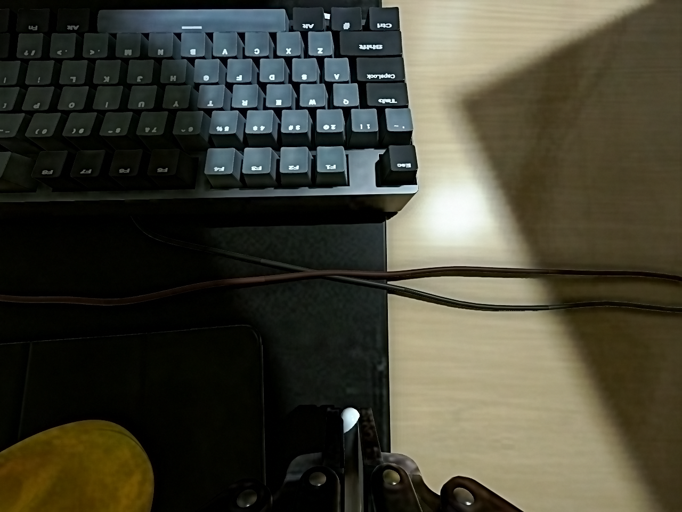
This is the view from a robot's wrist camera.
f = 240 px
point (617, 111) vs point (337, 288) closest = point (337, 288)
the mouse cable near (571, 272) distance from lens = 15 cm
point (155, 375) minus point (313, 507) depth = 7 cm
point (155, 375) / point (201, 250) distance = 7 cm
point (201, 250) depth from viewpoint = 16 cm
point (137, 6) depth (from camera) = 18 cm
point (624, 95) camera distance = 18 cm
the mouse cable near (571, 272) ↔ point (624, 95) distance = 15 cm
